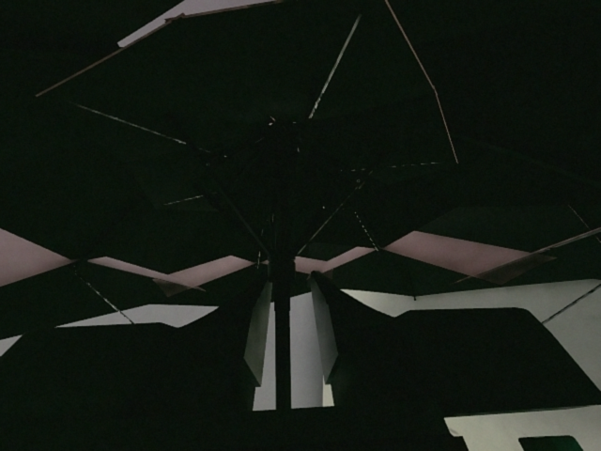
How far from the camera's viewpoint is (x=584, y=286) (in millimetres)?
216

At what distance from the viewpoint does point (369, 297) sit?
1.681 ft

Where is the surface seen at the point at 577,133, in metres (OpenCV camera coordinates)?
(0.118, -0.039, 0.089)

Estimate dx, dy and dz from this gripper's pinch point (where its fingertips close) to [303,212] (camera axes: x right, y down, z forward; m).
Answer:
(0.010, -0.043, 0.083)

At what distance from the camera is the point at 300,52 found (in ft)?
0.217

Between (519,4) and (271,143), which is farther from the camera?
(271,143)

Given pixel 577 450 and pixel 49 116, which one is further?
pixel 49 116

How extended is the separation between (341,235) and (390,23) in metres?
0.231

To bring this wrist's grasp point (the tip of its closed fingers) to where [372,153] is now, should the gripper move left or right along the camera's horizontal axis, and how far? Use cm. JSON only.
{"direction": "right", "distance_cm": 5.3}

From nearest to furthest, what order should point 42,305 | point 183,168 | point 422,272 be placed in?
point 183,168 → point 42,305 → point 422,272

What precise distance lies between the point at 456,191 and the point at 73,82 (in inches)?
8.86

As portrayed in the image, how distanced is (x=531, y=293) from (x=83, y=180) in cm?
44.8

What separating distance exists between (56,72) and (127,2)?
0.040m

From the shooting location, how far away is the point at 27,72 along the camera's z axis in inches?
2.94

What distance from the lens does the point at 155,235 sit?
8.15 inches

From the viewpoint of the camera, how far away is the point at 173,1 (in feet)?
0.253

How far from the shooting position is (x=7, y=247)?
0.539ft

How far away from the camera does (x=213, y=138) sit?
128 millimetres

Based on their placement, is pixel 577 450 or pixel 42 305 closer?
pixel 577 450

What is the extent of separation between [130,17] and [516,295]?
1.375 feet

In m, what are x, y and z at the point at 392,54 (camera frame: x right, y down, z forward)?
(0.028, -0.052, 0.063)

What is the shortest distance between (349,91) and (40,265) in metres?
0.234

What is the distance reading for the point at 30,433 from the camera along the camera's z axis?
0.023 m

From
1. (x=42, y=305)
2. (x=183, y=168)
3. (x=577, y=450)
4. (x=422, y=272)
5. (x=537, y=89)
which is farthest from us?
(x=422, y=272)

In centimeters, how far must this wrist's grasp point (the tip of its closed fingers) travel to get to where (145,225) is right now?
14.9

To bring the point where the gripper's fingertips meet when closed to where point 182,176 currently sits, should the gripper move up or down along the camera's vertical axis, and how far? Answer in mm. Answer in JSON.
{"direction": "up", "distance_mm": 64}

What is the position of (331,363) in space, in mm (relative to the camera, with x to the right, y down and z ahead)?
(13, 56, 85)
